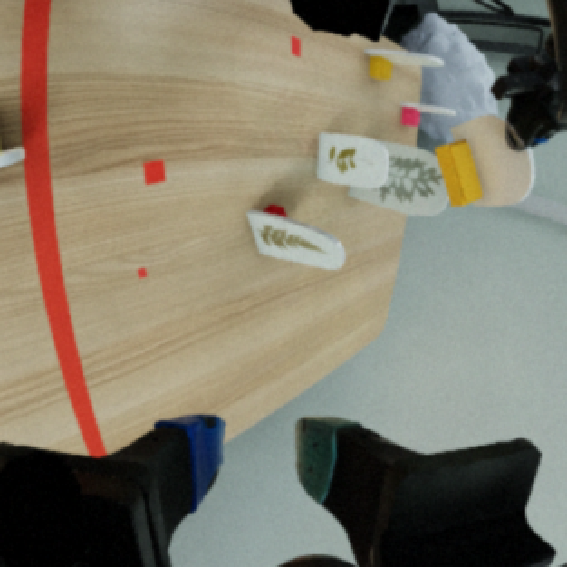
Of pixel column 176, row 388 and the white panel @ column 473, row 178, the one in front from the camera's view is the white panel @ column 473, row 178.
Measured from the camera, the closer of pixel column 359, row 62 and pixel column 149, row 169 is pixel column 149, row 169.
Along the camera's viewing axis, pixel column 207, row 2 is 0.26 m out.
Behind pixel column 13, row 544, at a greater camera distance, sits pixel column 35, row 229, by 0.22 m.
